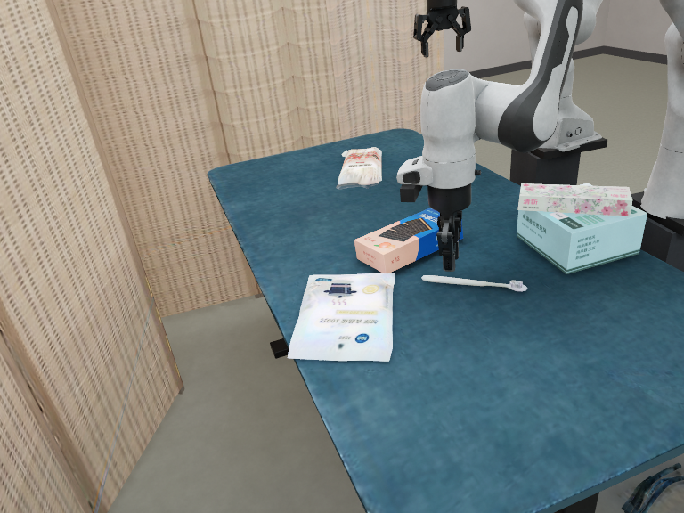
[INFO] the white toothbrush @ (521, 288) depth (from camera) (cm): 99.1
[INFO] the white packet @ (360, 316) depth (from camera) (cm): 95.1
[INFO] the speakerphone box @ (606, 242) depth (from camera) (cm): 101.6
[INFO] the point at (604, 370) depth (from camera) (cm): 80.0
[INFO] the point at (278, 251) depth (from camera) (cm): 121.6
